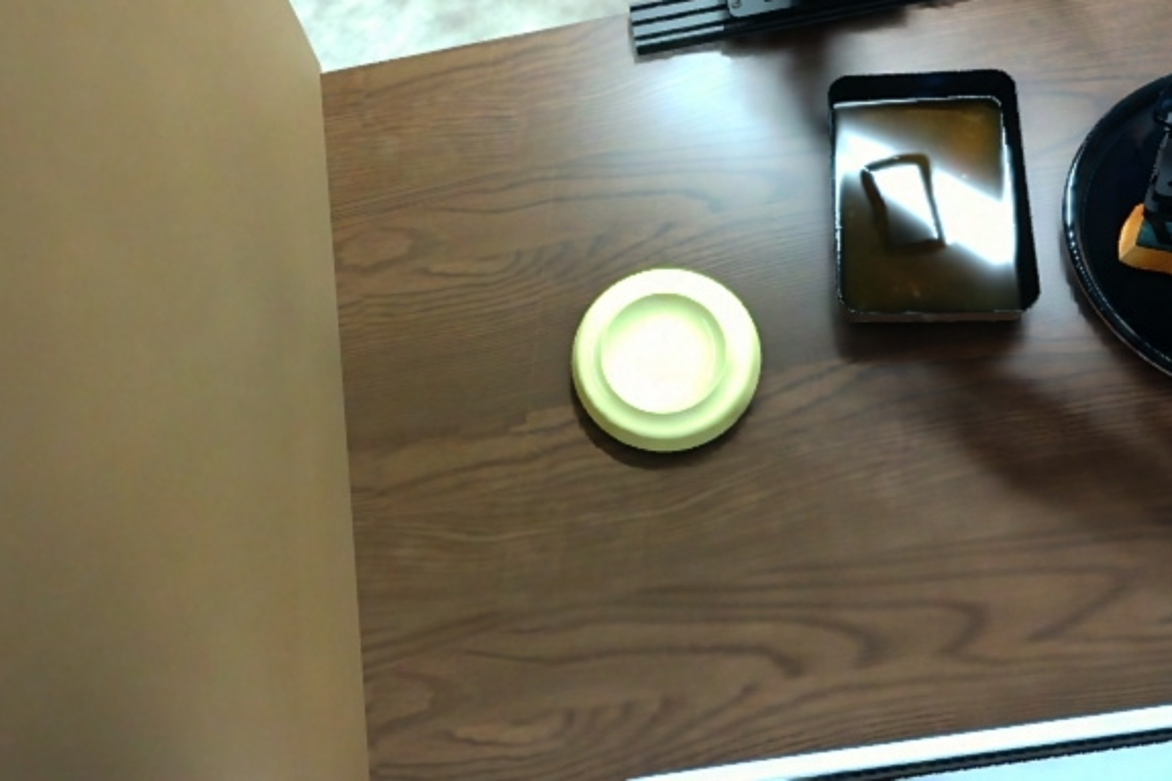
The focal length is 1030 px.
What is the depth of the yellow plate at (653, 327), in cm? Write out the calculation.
True size ~ 17.9 cm
Edge pixels: (573, 359), (760, 359)
Size in pixels = 760 - 573 = 187 px
Distance from the camera = focal length * true size / size in pixels = 1030 * 17.9 / 187 = 98.6 cm
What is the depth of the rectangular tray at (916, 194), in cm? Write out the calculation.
True size ~ 18.6 cm
Edge pixels: (831, 202), (1028, 192)
Size in pixels = sqrt((1028 - 831)**2 + (202 - 192)**2) = 197 px
Distance from the camera = focal length * true size / size in pixels = 1030 * 18.6 / 197 = 97.2 cm
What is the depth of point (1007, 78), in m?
1.03
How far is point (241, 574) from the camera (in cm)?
70.6
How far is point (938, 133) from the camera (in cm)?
105.9
